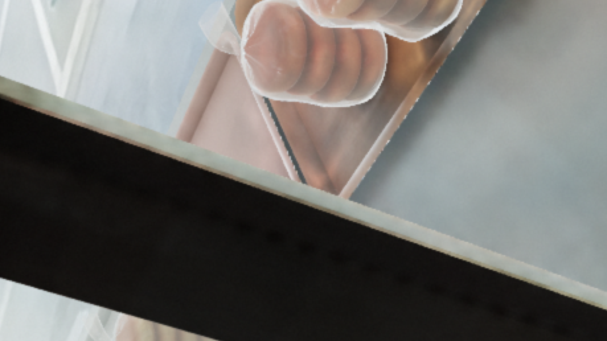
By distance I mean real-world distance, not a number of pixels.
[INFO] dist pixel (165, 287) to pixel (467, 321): 5.3 cm
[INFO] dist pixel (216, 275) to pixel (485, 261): 4.9 cm
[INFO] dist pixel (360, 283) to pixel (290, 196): 1.9 cm
